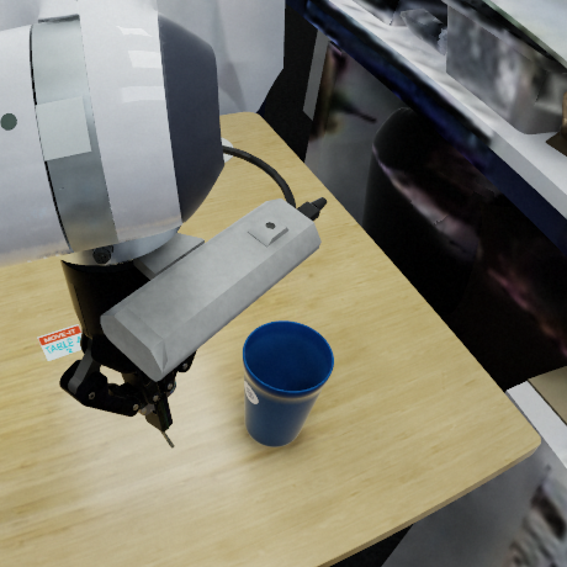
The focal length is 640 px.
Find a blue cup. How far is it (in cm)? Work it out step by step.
Pixel: (273, 354)
Edge pixels: (244, 383), (325, 383)
Apparent span = 325 − 244 = 81 px
True span ≈ 7.6 cm
Distance from the camera = focal length × true span / apparent span = 640 × 7.6 / 81 = 60.0 cm
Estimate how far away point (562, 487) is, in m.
0.734
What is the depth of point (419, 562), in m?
1.096
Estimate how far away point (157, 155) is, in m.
0.217
